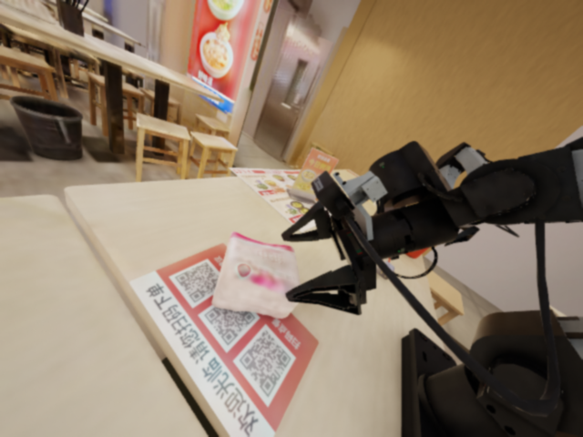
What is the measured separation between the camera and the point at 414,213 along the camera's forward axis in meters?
0.208

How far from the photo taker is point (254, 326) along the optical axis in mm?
212

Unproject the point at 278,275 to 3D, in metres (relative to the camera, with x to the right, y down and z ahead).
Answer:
(-0.016, 0.068, 0.212)

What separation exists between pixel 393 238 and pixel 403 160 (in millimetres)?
103

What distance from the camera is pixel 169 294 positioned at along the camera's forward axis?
19.9cm

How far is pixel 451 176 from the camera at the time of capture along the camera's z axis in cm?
73.3

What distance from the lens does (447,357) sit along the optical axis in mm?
268

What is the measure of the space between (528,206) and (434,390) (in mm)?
209

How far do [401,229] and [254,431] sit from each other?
233 millimetres

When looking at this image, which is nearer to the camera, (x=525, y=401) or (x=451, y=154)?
(x=525, y=401)

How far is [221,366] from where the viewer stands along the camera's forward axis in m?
0.170

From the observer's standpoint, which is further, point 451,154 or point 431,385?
point 451,154

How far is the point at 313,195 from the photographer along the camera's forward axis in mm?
586

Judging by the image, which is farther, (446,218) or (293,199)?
(293,199)

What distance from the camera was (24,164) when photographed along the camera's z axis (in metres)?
1.072

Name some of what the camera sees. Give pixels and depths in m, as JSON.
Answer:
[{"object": "white tissue pack", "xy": [252, 264], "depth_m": 0.204}, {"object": "red qr code sheet", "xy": [252, 384], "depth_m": 0.170}, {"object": "black waste bin", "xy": [49, 124], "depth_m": 1.074}]

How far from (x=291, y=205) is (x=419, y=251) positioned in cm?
44.5

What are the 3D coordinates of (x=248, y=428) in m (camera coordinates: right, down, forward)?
(-0.036, 0.175, 0.147)
